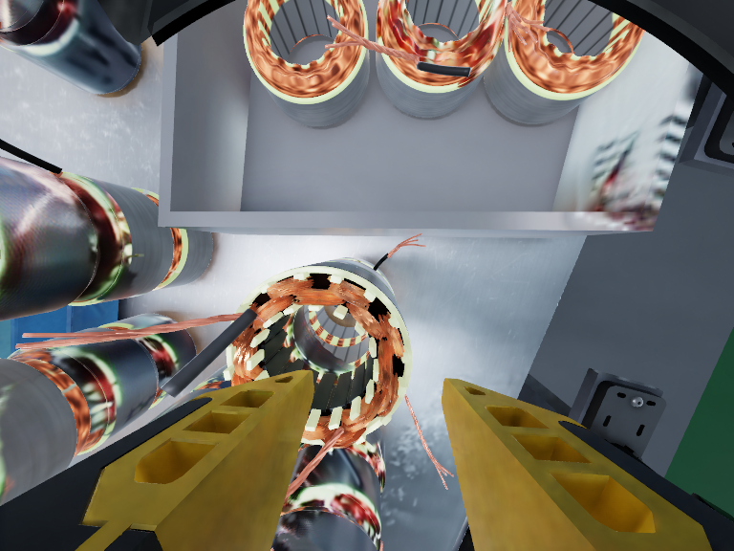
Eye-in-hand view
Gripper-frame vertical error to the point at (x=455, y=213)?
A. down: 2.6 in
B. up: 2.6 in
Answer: B.
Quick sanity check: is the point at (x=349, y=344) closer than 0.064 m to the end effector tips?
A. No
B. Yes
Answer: A.
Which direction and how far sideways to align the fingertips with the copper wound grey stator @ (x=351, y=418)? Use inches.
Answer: left: 0.5 in
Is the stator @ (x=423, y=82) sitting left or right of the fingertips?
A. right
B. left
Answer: A.
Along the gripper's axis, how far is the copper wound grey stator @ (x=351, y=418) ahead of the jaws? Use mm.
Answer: 17 mm
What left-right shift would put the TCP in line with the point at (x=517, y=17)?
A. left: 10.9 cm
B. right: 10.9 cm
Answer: B.
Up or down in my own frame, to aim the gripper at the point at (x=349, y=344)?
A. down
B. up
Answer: A.
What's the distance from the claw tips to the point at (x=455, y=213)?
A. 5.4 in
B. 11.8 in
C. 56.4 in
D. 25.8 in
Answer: A.
